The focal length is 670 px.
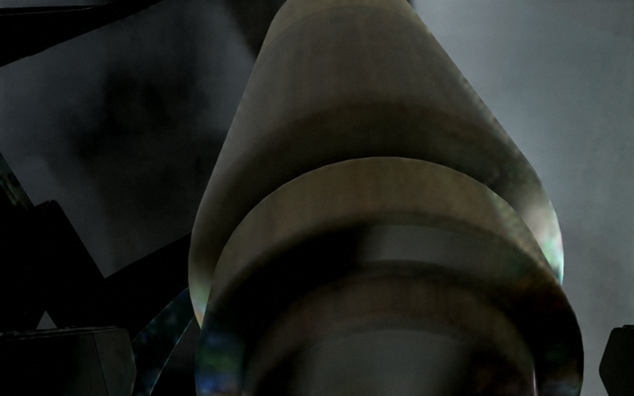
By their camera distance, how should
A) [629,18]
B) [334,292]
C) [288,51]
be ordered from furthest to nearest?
[629,18]
[288,51]
[334,292]

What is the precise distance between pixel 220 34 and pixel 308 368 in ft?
0.77

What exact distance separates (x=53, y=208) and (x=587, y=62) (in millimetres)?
237

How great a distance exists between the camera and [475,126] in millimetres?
113

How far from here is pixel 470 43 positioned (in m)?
0.30

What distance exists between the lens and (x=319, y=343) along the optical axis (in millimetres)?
84

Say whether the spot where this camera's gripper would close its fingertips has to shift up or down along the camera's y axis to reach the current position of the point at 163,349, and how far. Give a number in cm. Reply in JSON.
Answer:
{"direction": "down", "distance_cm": 3.1}

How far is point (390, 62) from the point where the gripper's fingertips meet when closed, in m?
0.05

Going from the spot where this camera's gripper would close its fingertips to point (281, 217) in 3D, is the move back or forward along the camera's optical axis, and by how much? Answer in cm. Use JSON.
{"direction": "back", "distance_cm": 2.2}

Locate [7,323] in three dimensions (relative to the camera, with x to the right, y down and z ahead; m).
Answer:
(-0.102, 0.041, 0.221)

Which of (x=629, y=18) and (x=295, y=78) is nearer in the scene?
(x=295, y=78)

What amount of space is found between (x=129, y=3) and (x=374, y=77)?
131mm

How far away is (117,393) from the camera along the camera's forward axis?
11.2 centimetres

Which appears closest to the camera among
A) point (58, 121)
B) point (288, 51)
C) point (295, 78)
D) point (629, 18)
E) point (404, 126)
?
point (404, 126)

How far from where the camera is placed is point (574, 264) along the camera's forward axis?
34.5 cm

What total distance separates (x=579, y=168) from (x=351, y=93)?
9.37 inches

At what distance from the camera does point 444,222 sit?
0.289 ft

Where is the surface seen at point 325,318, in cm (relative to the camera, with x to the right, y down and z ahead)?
(0.1, 1.5, 8.6)

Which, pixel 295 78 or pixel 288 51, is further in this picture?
pixel 288 51

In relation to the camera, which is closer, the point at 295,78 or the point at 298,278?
the point at 298,278

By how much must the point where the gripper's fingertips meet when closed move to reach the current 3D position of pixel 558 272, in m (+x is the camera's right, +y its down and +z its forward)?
(0.034, -0.008, 0.002)

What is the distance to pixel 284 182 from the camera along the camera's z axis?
11.0cm

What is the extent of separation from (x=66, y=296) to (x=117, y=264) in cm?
10.9

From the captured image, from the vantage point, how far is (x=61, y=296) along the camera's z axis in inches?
9.26

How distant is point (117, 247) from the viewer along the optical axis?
1.124ft

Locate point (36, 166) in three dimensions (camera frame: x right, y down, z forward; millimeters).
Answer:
(-136, -15, 324)

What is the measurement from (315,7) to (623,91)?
6.64 inches
